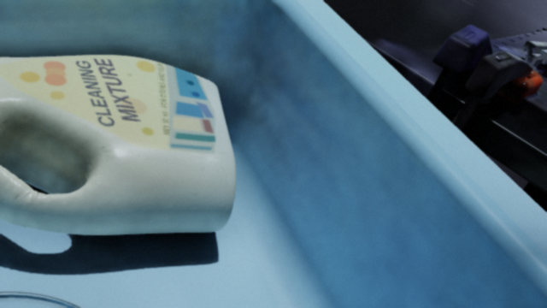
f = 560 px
how far away is pixel (238, 70) from the camera in this shot
[centimetres] Roughly is fine.
around 19 cm
Nearer to camera: pixel (132, 249), or pixel (449, 287)?
pixel (449, 287)
Less than 10 cm from the camera: is that where pixel (413, 229) is?
no
Is pixel (117, 177) nearer to the camera than pixel (144, 85), or the other way round?
pixel (117, 177)
